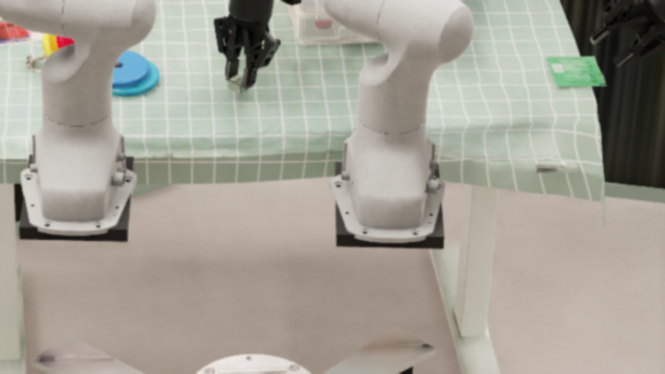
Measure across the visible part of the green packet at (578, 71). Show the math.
Physical size ≈ 8.9 cm
Endpoints: (550, 71), (600, 71)
Apparent size = 600 - 550 = 50 px
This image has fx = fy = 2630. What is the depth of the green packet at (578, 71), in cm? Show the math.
Depth = focal length · physical size / apparent size = 2630 · 8.9 / 50 = 468.1 cm
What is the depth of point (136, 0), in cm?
400.8
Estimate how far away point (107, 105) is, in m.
4.151
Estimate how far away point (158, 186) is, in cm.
551.6
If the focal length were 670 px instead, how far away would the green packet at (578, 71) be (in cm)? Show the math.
Depth = focal length · physical size / apparent size = 670 · 8.9 / 50 = 119.3 cm
